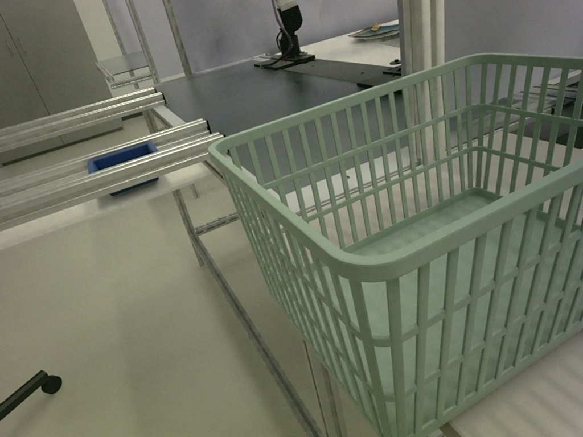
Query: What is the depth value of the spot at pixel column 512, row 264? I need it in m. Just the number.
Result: 0.313
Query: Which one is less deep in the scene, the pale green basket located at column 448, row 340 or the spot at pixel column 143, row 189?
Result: pale green basket located at column 448, row 340
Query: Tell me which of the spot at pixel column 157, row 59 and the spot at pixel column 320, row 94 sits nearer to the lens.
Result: spot at pixel column 320, row 94
